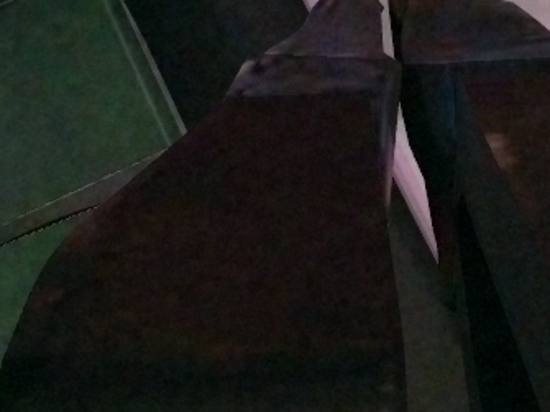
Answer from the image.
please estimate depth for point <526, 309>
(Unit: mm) About 93 millimeters.
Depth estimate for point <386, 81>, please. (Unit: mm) About 122 millimeters.
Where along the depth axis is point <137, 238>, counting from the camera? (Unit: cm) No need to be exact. About 9 centimeters.
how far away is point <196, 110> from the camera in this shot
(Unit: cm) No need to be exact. About 20 centimeters.
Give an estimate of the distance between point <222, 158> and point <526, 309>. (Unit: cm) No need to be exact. About 2 centimeters.
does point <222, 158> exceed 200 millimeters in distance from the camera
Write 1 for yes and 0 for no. 0
